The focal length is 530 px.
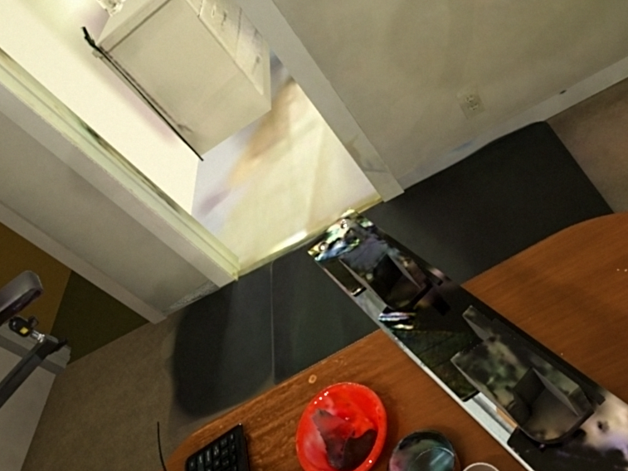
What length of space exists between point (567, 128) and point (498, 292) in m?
1.40

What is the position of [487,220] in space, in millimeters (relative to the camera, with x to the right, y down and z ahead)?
(603, -50, 1877)

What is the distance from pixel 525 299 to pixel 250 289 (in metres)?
1.77

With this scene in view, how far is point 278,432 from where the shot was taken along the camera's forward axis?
849mm

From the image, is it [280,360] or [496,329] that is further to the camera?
[280,360]

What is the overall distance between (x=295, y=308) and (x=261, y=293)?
0.26 m

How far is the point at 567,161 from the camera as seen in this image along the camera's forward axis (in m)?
1.84

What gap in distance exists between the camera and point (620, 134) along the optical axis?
5.928 feet

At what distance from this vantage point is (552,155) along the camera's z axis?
1895 mm

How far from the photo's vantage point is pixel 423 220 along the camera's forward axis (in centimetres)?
204.7

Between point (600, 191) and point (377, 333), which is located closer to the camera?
point (377, 333)

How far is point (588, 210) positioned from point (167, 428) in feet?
5.85

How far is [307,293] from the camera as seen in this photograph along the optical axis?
216.3 centimetres

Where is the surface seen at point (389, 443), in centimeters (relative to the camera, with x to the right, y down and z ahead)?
(10.6, 29.3, 73.0)

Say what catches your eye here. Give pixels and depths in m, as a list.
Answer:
- red bowl (362, 399): 0.756 m

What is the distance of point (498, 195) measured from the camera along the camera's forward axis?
192.0cm

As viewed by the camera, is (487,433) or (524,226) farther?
(524,226)

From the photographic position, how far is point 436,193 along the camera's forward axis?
2.10 m
